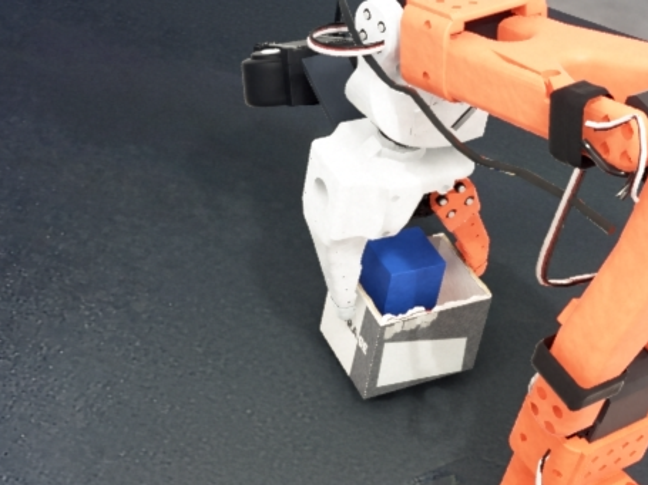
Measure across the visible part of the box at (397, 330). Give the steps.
Physical span ≈ 7.8 cm
Edges: (341, 362), (482, 284)
Apparent span = √((482 - 341)² + (362 - 284)²) = 161 px
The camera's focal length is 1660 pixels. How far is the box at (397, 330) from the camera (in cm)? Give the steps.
Distance = focal length · physical span / apparent span = 1660 · 7.8 / 161 = 80.4 cm
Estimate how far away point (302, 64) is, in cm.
75.2
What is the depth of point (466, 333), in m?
0.790
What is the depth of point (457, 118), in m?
0.713
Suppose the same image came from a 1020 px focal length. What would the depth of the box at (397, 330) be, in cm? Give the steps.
Distance = focal length · physical span / apparent span = 1020 · 7.8 / 161 = 49.4 cm
